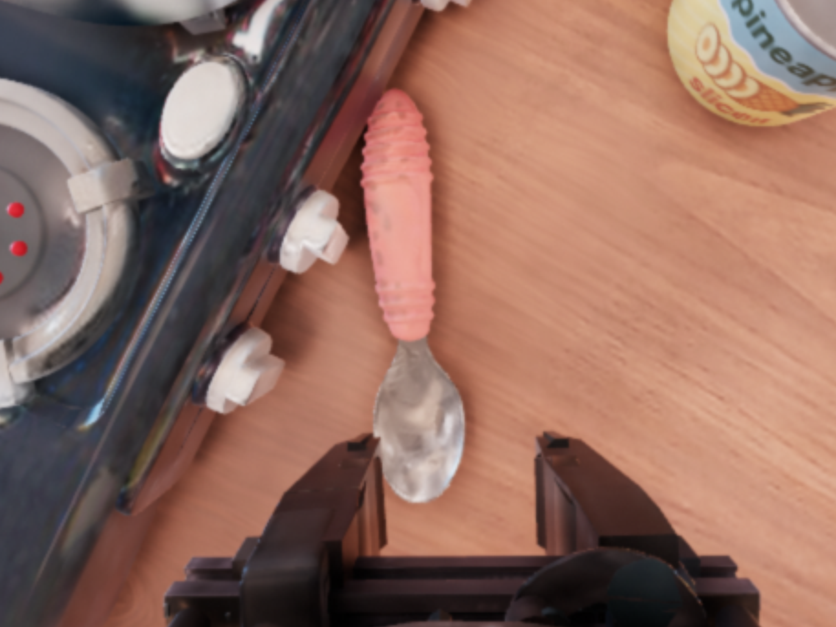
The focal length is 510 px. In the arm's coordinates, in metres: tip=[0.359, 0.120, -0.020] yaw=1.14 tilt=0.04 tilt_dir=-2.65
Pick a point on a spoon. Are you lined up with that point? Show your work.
Spoon: at (419, 454)
Going straight down, the gripper lands at: (459, 427)
Offset right in the image ≈ -0.014 m
Offset up in the image ≈ -0.010 m
Image right, in the arm's axes = (cos(yaw), sin(yaw)) = (cos(1.14), sin(1.14)) = (0.418, 0.909)
Image up, in the arm's axes = (-sin(yaw), cos(yaw)) = (-0.909, 0.418)
Move = offset right × image right + offset up × image up = -0.014 × (0.418, 0.909) + (-0.010) × (-0.909, 0.418) = (0.003, -0.017) m
New position = tip + move = (0.359, 0.120) + (0.003, -0.017) = (0.362, 0.103) m
Distance to move = √(0.003² + (-0.017)²) = 0.017 m
Lined up (within 0.02 m)? 0.017 < 0.02, so yes
